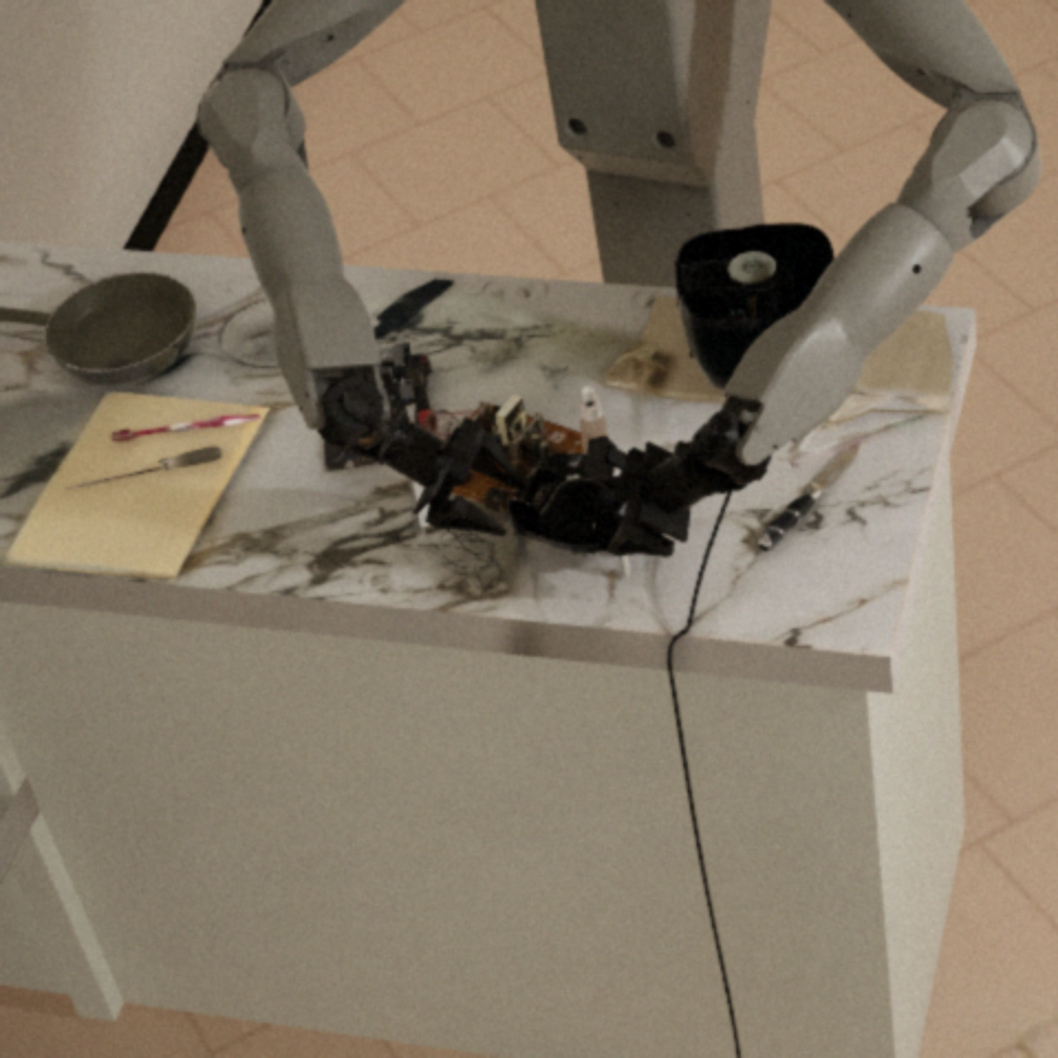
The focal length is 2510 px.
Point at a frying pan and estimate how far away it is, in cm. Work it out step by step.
Position in the image: (80, 340)
Endpoints: (47, 350), (195, 309)
Apparent size = √((195 − 47)² + (350 − 309)²) = 154 px
True size ≈ 19.8 cm
Depth = focal length × true size ÷ apparent size = 2510 × 19.8 ÷ 154 = 322.7 cm
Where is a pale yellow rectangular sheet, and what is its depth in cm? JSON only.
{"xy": [122, 523], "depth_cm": 302.9}
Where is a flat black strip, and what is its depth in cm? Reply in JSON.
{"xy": [415, 296], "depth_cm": 329.8}
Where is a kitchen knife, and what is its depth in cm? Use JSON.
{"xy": [776, 525], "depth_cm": 289.6}
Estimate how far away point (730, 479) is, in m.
2.674
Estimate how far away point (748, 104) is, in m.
3.259
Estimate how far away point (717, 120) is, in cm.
316.3
